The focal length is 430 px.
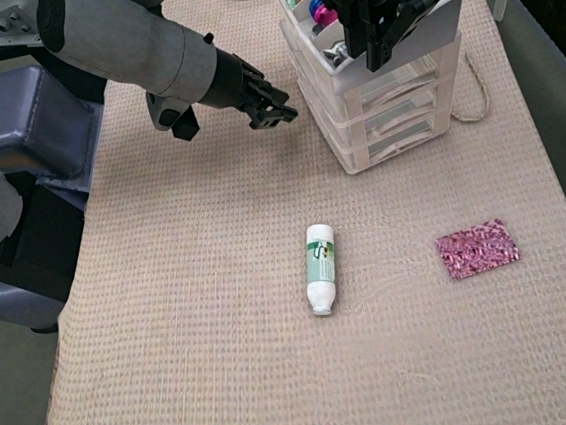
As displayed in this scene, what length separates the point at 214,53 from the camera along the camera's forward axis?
51.0 cm

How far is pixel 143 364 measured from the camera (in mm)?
597

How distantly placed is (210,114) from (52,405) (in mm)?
494

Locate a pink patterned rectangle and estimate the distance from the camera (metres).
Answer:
(494, 249), 0.539 metres

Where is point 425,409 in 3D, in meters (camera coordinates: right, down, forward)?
(0.160, 0.220, 0.494)

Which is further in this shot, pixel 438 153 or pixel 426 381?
pixel 438 153

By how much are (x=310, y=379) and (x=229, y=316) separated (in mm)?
137

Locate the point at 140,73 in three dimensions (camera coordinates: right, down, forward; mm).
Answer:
(-155, -151, 467)

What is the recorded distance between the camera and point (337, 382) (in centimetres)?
52.8

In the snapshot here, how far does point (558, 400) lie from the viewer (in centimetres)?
46.6

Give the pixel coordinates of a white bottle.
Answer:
(319,264)

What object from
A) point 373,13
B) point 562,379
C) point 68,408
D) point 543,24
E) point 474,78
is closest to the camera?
point 373,13

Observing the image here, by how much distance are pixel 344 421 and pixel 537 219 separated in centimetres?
34.4

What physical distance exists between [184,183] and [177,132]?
15.8cm

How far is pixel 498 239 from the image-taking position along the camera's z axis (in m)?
0.542

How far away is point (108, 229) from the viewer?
0.704 meters

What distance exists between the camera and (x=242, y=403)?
1.791 feet

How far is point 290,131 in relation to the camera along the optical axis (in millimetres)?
694

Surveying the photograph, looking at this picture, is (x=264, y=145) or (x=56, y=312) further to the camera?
(x=56, y=312)
